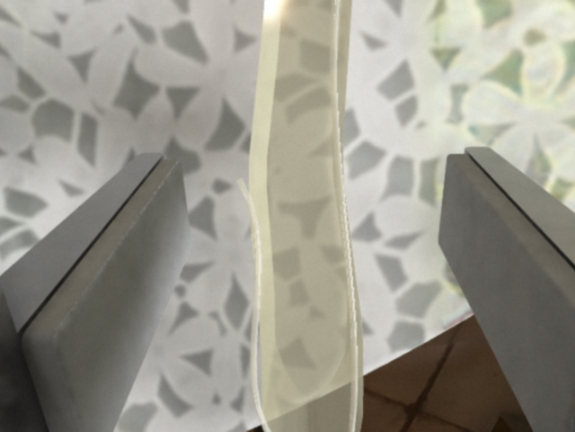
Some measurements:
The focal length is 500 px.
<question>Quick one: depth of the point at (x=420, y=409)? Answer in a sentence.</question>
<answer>Relative to the camera, the point at (x=420, y=409) sits at a depth of 93.0 centimetres.</answer>
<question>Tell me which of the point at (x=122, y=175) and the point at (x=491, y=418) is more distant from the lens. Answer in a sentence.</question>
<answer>Measured from the camera, the farther of the point at (x=122, y=175) and the point at (x=491, y=418) is the point at (x=491, y=418).</answer>
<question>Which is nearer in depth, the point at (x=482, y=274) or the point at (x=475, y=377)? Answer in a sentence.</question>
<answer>In the depth comparison of the point at (x=482, y=274) and the point at (x=475, y=377), the closer one is the point at (x=482, y=274).</answer>
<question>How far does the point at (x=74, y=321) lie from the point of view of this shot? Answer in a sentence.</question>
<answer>The point at (x=74, y=321) sits 4.7 centimetres from the camera.</answer>
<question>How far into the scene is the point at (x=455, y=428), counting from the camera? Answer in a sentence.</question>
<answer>The z-distance from the camera to the point at (x=455, y=428) is 93.5 centimetres.</answer>
